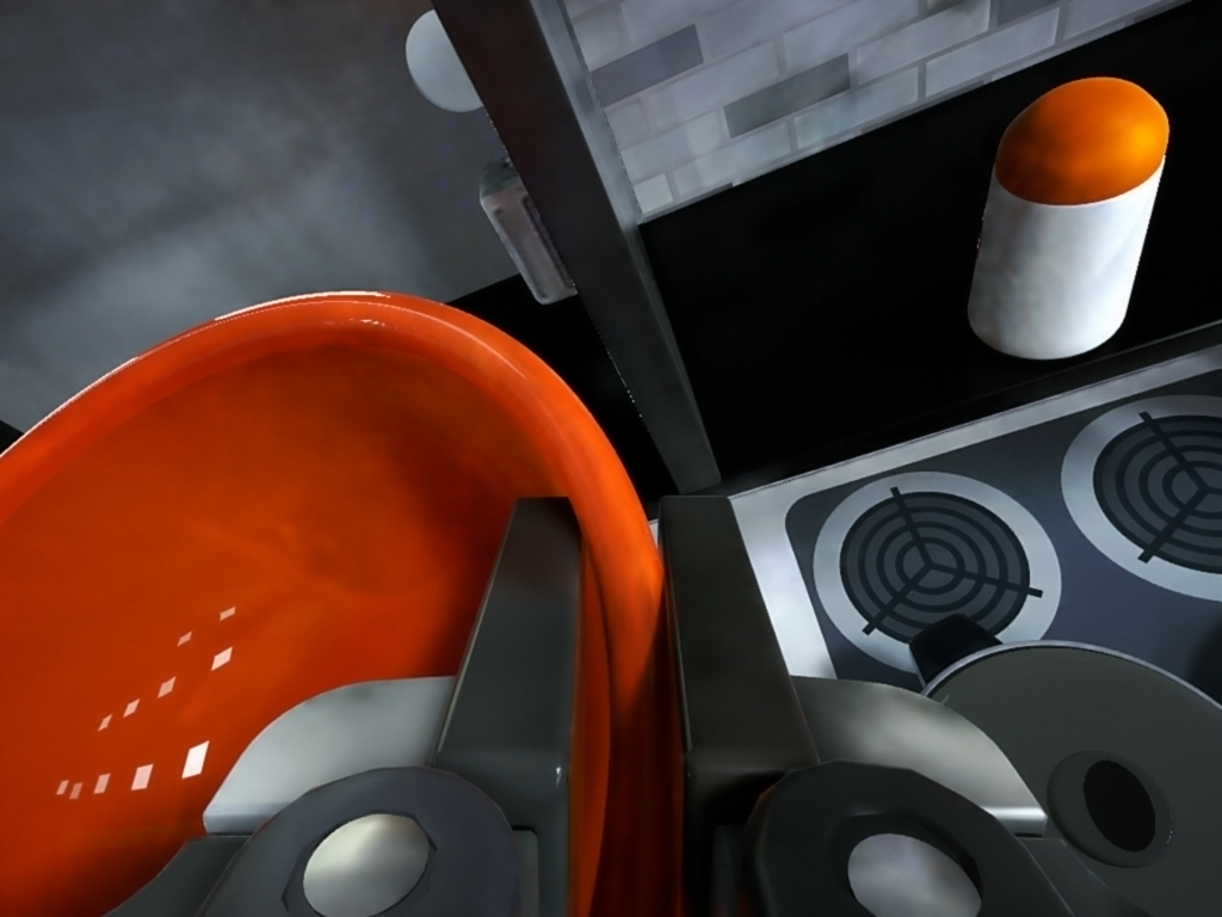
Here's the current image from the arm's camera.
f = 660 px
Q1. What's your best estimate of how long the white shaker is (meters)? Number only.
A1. 0.060

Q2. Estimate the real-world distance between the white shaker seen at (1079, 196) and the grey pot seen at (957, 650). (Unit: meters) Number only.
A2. 0.200

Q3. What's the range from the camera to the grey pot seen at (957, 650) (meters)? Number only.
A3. 0.272

